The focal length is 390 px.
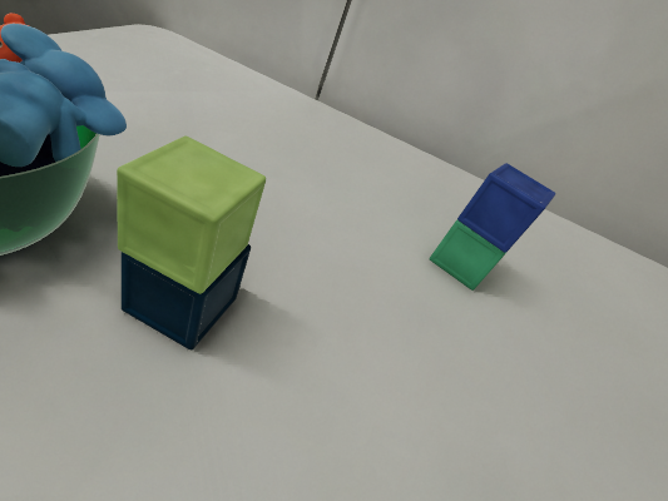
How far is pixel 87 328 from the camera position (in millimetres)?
226

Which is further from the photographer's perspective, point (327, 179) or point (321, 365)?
point (327, 179)

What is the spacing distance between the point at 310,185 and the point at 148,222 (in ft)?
0.870

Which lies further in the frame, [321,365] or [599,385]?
[599,385]

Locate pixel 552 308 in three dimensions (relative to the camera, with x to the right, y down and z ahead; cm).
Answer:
(23.5, 6.3, 42.7)

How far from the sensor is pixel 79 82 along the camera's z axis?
0.719ft

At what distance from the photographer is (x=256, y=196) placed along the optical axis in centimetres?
21.2

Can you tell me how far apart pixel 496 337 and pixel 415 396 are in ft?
0.405

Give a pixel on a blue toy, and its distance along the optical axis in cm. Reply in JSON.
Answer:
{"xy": [50, 94], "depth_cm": 20.1}

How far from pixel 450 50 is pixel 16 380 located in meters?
0.607

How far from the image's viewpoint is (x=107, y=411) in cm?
19.8

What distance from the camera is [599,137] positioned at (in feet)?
1.865

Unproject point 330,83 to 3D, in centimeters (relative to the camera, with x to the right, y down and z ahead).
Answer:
(-0.7, -27.3, 62.9)

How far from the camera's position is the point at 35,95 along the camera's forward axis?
193 mm

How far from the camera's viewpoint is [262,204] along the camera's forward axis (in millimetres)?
379

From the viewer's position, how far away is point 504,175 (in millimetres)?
356

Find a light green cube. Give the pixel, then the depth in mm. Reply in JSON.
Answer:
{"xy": [163, 223], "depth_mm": 184}

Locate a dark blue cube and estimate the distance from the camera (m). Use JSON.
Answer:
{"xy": [191, 322], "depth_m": 0.221}

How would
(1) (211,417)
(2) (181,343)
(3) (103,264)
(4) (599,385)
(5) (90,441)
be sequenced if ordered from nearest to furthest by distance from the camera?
1. (5) (90,441)
2. (1) (211,417)
3. (2) (181,343)
4. (3) (103,264)
5. (4) (599,385)

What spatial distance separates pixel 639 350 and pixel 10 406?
54.6 centimetres
